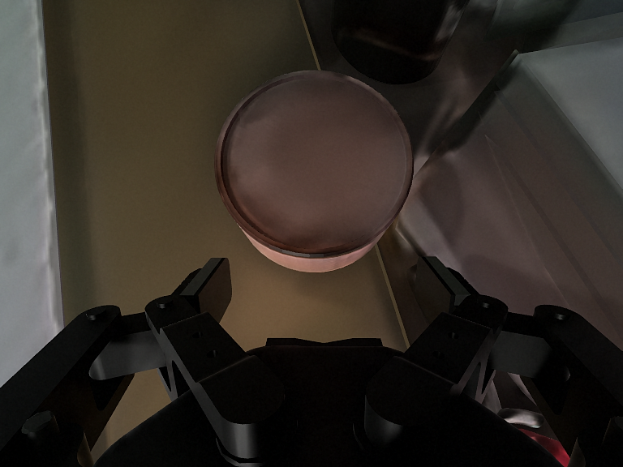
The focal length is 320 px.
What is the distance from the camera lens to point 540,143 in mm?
114

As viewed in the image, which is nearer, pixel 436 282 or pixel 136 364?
pixel 136 364

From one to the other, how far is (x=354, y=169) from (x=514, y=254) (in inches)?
3.30

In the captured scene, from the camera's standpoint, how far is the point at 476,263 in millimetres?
159

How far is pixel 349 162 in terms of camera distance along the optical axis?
0.138 metres

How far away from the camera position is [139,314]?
4.15 inches

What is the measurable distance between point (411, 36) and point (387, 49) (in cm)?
1.5

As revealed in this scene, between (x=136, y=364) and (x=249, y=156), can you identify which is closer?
(x=136, y=364)

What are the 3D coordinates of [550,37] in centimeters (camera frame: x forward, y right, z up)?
(19.1, 14.3, 11.8)

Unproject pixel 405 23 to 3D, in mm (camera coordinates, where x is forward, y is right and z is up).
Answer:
(161, 48, 106)

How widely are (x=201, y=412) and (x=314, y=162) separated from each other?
0.103 m

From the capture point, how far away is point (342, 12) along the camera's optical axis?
7.20 inches

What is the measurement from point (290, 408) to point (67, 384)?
0.053 metres

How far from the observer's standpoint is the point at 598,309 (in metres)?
0.118

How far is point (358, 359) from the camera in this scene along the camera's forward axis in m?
0.077

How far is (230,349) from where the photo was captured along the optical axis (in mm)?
72

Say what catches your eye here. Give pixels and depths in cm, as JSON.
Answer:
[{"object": "pink round tin", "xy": [350, 259], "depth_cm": 15.2}]

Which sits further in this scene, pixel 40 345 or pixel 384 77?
pixel 384 77
